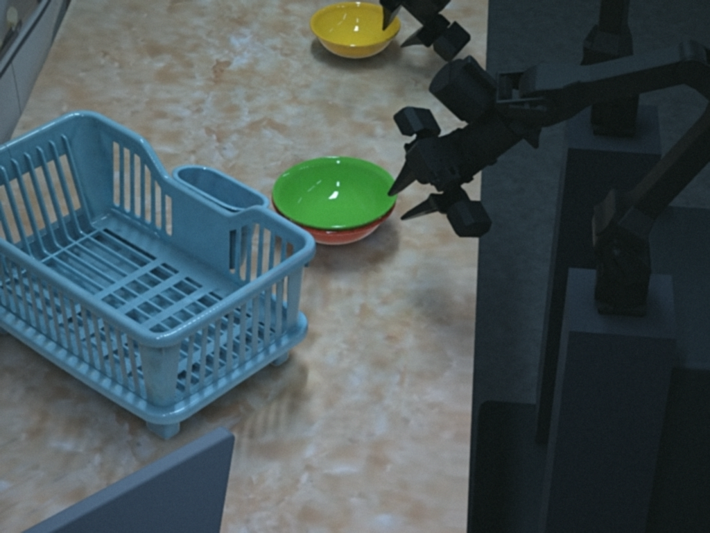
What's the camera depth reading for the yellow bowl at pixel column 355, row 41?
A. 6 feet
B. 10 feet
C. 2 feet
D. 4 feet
B
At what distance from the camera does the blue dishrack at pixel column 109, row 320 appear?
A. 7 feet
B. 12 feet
A
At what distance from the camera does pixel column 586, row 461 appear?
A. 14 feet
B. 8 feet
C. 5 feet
B
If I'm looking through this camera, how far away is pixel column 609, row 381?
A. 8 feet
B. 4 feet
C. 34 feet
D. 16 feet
A
